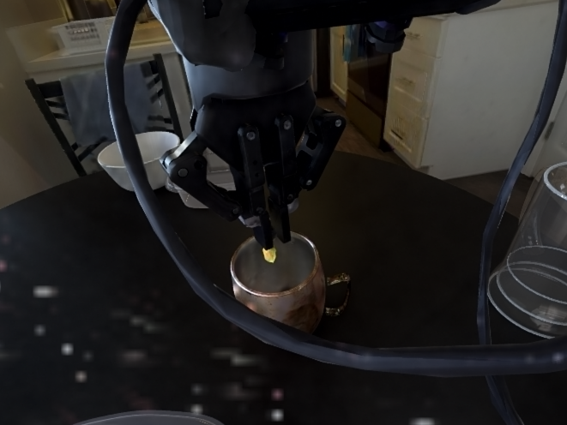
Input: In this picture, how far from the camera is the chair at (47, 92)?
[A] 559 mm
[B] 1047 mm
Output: [B] 1047 mm
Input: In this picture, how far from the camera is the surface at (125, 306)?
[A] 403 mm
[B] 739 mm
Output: [A] 403 mm
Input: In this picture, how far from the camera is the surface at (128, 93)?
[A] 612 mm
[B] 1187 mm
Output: [B] 1187 mm
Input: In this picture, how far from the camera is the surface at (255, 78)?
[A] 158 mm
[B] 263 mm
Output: [A] 158 mm
